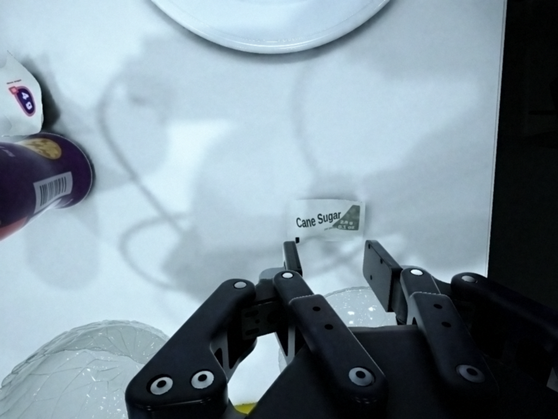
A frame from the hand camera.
point 37,22 depth from viewpoint - 17.9 centimetres
the small white packet at 25,103 to point 518,356 depth separation - 8.3 centimetres
depth reading for point 302,160 - 20.6 centimetres
line length the small white packet at 25,103 to point 22,15 - 4.9 centimetres
